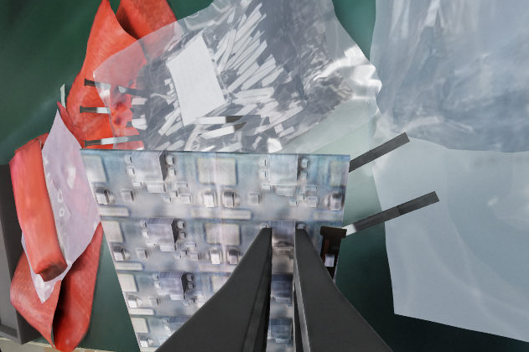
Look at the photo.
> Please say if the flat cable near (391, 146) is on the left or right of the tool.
right
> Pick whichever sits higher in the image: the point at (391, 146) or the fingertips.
the point at (391, 146)
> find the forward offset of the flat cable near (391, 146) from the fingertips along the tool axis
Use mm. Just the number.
105
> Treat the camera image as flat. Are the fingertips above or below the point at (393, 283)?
above
